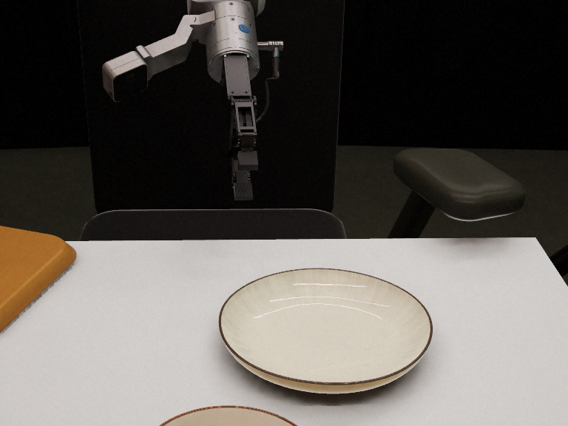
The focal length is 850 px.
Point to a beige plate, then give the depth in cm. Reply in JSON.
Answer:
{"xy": [303, 317], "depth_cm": 76.8}

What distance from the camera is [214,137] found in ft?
4.667

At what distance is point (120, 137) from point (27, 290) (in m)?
0.658

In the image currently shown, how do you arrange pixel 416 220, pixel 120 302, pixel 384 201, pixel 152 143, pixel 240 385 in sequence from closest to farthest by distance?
pixel 240 385 < pixel 120 302 < pixel 416 220 < pixel 152 143 < pixel 384 201

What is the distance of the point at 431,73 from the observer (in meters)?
2.697

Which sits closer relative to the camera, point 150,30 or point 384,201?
point 150,30

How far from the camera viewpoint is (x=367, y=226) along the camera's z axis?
230.1 centimetres

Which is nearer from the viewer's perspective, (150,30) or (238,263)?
(238,263)

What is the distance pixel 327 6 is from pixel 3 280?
74.2 cm

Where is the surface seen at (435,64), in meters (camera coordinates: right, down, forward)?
(0.476, -0.467, 2.689)

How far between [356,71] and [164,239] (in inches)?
57.57

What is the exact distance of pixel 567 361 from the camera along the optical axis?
72.8cm

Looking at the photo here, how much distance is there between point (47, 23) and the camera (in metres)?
2.558

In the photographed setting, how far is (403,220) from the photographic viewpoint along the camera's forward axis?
108.7cm

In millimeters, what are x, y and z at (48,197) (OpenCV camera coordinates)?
(-668, -45, 2423)

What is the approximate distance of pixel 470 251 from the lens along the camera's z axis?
0.896m

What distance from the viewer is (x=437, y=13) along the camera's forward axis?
2.631 meters

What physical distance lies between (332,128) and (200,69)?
0.239m
